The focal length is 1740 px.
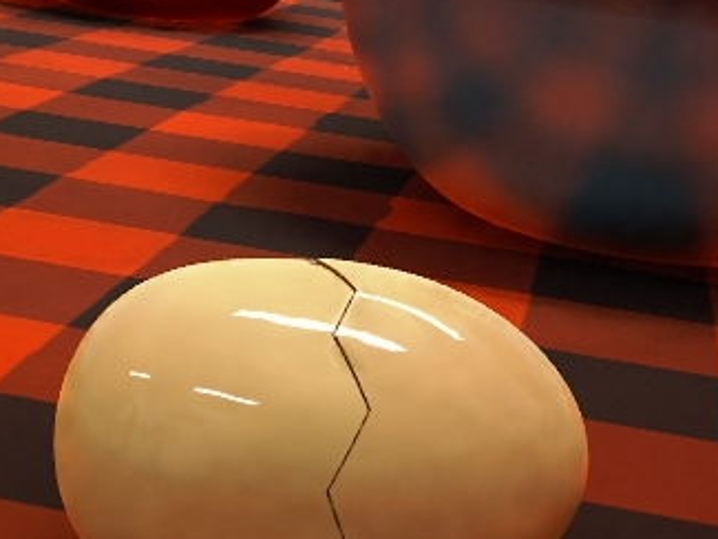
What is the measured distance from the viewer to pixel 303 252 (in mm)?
397

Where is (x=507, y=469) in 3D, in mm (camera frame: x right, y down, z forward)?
(17, 23, 198)

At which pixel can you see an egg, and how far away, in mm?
(498, 434), 198 mm

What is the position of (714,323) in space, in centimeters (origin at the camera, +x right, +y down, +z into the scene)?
(7.8, 1.2, 38.4)

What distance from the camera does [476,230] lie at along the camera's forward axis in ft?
1.451

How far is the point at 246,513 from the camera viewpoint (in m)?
0.191

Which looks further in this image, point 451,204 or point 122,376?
point 451,204

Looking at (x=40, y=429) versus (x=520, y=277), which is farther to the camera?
(x=520, y=277)

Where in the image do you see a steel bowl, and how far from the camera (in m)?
(518, 74), 0.392 m

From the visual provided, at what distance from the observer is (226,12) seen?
77.7 centimetres

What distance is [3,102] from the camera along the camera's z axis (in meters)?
0.534

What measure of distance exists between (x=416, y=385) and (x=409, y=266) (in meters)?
0.204

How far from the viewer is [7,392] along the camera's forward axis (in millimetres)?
282

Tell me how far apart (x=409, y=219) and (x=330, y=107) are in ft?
0.545

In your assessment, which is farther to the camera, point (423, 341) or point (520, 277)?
point (520, 277)

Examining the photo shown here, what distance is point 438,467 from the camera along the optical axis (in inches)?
7.63

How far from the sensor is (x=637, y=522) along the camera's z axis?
263mm

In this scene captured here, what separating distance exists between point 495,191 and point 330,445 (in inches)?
9.26

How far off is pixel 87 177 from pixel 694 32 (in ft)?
0.527
